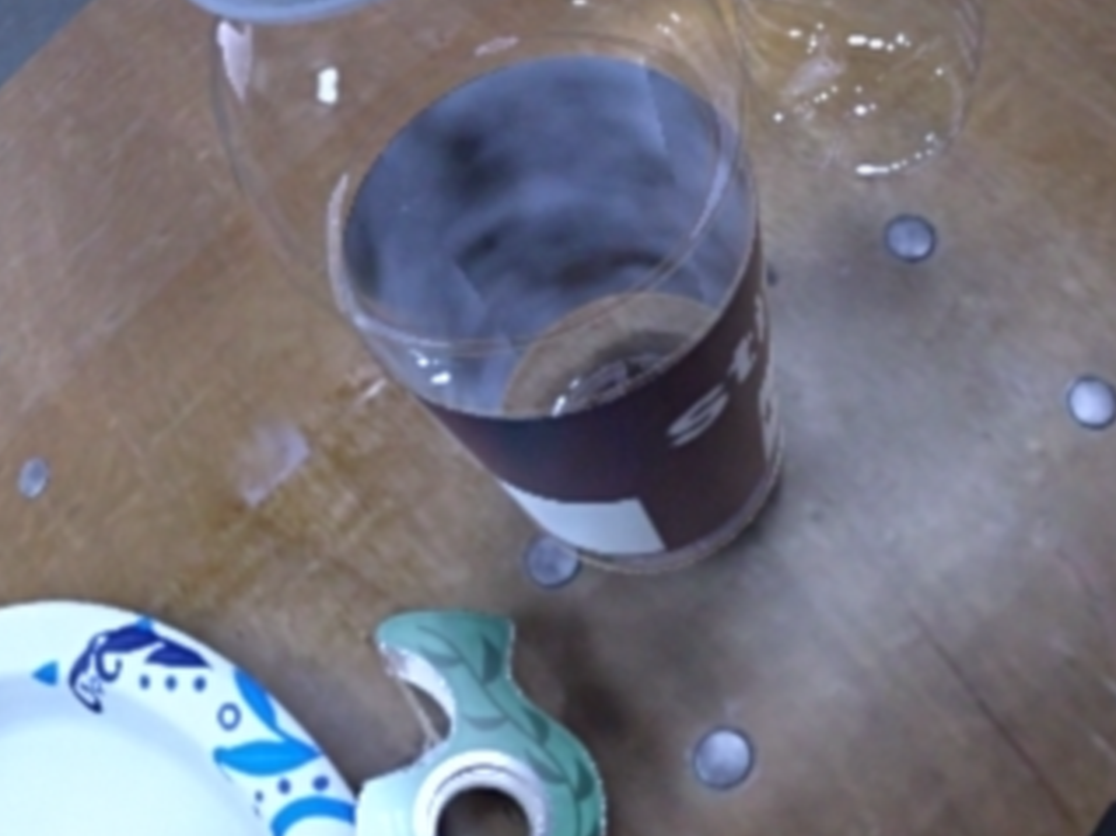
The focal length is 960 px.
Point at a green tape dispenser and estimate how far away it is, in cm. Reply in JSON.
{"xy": [456, 655], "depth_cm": 20.7}
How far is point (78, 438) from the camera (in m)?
0.295
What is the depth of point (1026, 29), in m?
0.230
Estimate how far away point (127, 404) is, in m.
0.292
